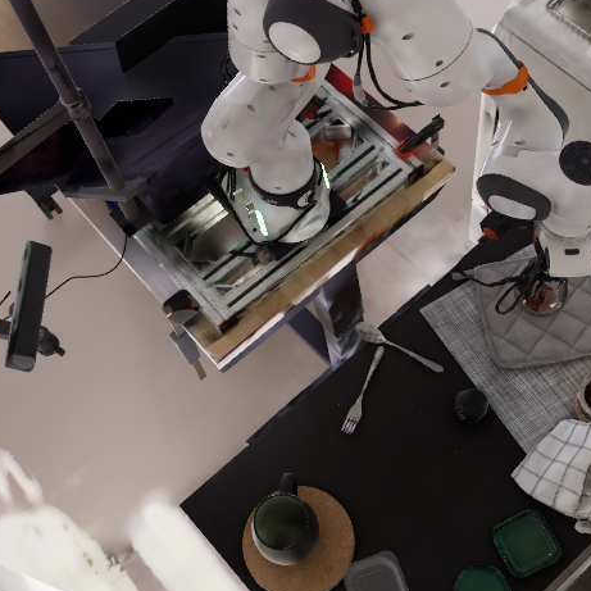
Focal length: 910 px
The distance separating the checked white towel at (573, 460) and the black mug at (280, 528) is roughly 0.5 m.
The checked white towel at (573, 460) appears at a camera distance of 1.4 m.
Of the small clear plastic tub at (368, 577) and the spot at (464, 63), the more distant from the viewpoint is the small clear plastic tub at (368, 577).
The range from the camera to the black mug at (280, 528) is 1.5 m.
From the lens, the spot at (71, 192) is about 1.7 m away.
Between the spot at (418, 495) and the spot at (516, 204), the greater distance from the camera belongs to the spot at (418, 495).
